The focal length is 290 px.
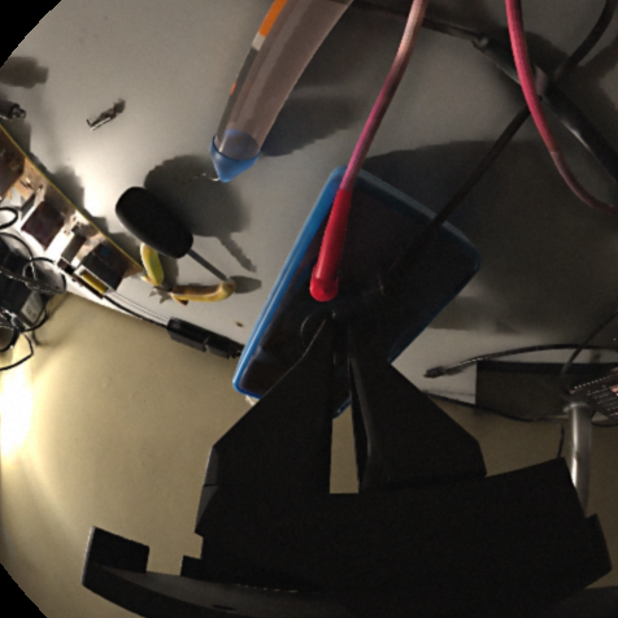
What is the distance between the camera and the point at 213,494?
4.0 cm

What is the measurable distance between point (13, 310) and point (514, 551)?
59.4cm

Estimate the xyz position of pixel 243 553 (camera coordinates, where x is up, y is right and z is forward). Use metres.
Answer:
(-0.038, -0.012, 0.034)

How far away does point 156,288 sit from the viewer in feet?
0.786

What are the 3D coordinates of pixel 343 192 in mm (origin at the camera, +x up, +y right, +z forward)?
(34, 9, 80)

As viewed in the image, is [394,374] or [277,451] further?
[394,374]

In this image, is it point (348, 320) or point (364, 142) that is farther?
point (348, 320)

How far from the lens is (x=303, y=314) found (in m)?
0.117

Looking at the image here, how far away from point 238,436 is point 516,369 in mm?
236

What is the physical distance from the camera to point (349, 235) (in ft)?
0.312

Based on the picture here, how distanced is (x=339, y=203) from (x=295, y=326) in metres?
0.057

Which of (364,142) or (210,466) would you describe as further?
(364,142)

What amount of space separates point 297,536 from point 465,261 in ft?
0.330

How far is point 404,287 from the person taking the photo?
0.297 ft

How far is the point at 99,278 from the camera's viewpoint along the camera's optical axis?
0.689ft

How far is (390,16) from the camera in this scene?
4.8 cm

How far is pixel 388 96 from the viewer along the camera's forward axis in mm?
63
